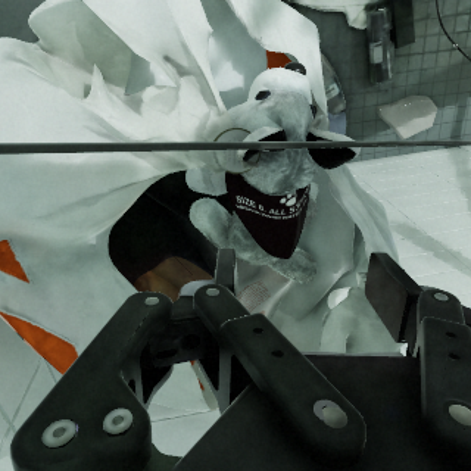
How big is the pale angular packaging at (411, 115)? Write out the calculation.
Physical span ≈ 18.3 cm
Edge pixels: (388, 123), (436, 108)
Span in pixels = √((436 − 388)² + (123 − 108)²) = 50 px
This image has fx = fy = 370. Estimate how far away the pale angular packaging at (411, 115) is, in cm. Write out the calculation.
Distance from the camera = focal length × physical span ÷ span in pixels = 370 × 18.3 ÷ 50 = 135.4 cm
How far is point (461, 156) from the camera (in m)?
1.327
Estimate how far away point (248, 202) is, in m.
0.250
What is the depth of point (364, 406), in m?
0.078
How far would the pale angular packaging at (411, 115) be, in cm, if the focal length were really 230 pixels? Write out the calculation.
Distance from the camera = focal length × physical span ÷ span in pixels = 230 × 18.3 ÷ 50 = 84.2 cm
